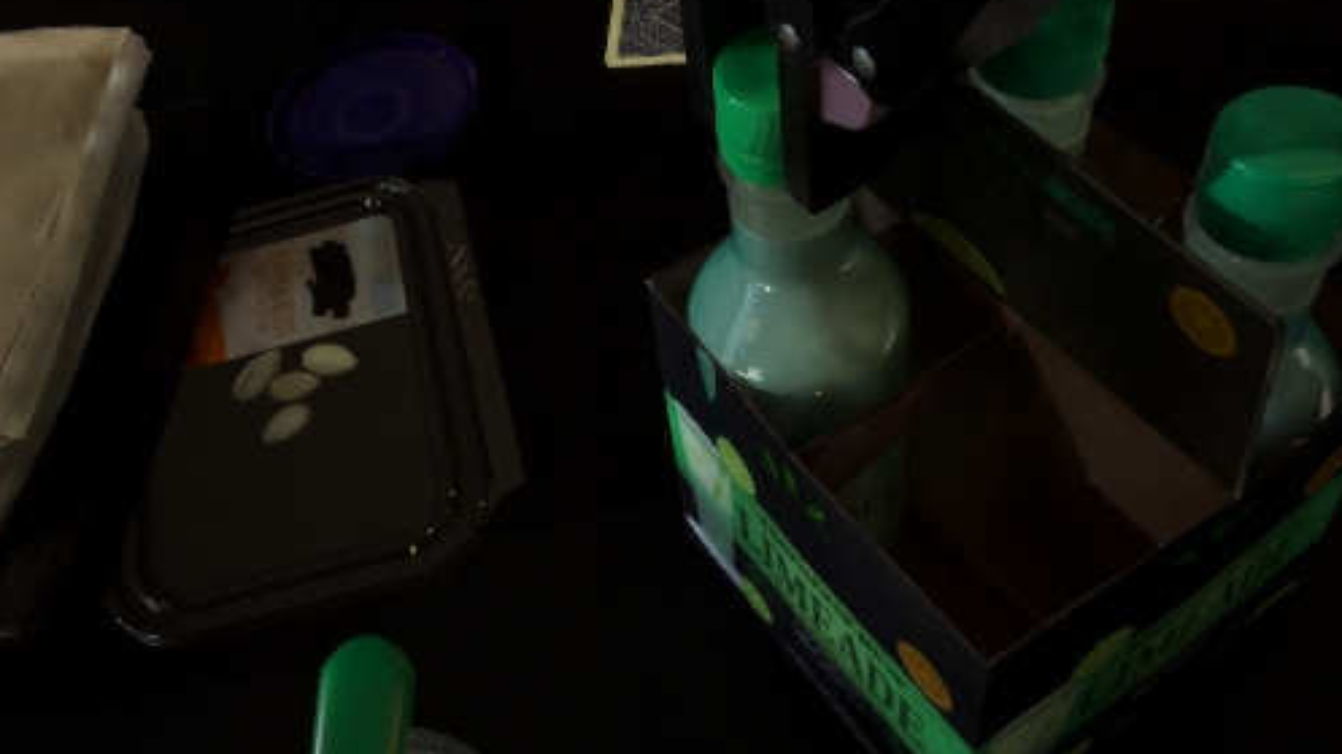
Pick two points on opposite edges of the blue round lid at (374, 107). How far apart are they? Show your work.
Physical span ~ 8.7 cm
Edge pixels: (270, 118), (477, 97)
Span in the image = sqrt((477 - 270)**2 + (118 - 97)**2) = 208 px
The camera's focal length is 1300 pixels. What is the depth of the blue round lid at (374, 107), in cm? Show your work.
Depth = focal length * physical span / span in the image = 1300 * 8.7 / 208 = 54.4 cm
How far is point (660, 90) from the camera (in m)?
0.509
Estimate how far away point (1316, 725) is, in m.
0.317
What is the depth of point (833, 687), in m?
0.328
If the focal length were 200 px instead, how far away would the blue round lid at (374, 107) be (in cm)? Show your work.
Depth = focal length * physical span / span in the image = 200 * 8.7 / 208 = 8.4 cm
